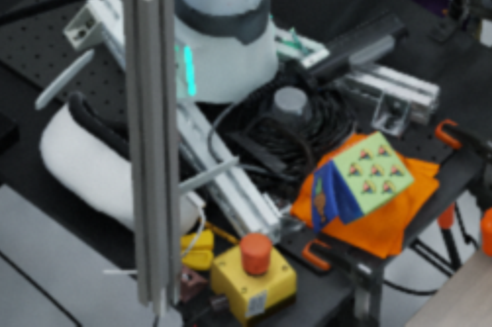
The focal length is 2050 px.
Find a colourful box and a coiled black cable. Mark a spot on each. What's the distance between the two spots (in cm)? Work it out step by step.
Colourful box: at (357, 192), depth ≈ 245.8 cm
Coiled black cable: at (247, 149), depth ≈ 254.6 cm
Gap in the image plane ≈ 14.5 cm
Depth gap = 254.6 − 245.8 = 8.8 cm
Straight-line distance = √(gap in the image plane² + depth gap²) = √(14.5² + 8.8²) = 17.0 cm
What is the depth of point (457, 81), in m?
2.74
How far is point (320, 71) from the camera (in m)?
2.63
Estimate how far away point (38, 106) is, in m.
2.52
